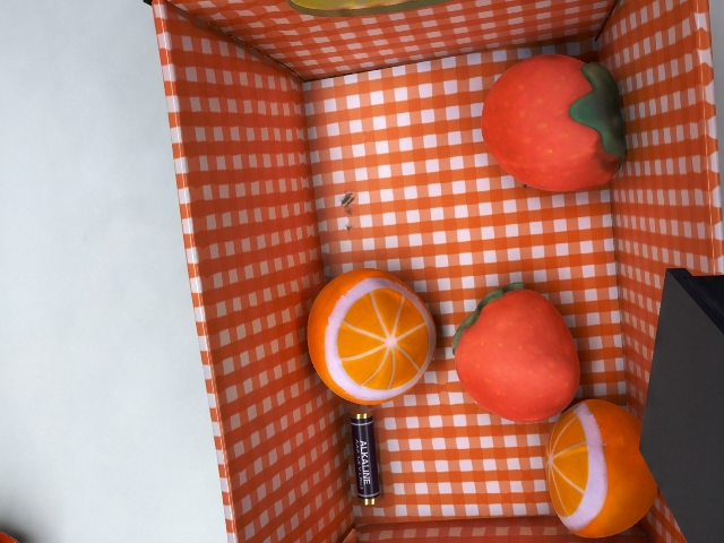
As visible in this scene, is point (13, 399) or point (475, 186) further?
point (13, 399)

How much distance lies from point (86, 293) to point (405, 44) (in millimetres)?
201

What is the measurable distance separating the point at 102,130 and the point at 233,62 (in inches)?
4.47

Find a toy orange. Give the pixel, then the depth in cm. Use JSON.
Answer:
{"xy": [385, 343], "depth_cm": 33.2}

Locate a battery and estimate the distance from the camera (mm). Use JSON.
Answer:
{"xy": [363, 480], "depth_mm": 375}

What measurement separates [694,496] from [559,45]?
0.294 metres

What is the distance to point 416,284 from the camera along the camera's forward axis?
0.365 meters

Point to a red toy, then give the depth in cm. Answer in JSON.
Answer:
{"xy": [560, 136], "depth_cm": 30.7}

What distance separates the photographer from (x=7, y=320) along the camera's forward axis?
1.368 ft

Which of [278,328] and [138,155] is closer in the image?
[278,328]

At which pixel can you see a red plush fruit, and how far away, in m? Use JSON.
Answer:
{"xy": [515, 356], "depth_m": 0.318}

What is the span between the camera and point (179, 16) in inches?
11.17

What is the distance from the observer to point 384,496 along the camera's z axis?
1.258 feet

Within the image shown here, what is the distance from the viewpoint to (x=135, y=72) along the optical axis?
386 millimetres

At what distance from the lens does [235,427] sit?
301mm

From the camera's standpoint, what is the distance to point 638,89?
0.297 meters

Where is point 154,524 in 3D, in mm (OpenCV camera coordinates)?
(-107, 130, 418)

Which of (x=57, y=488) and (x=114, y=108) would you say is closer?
(x=114, y=108)

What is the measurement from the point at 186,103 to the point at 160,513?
0.751ft

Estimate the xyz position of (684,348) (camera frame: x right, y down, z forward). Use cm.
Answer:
(2.9, 0.7, 7.4)

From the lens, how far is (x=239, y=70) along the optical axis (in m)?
0.313
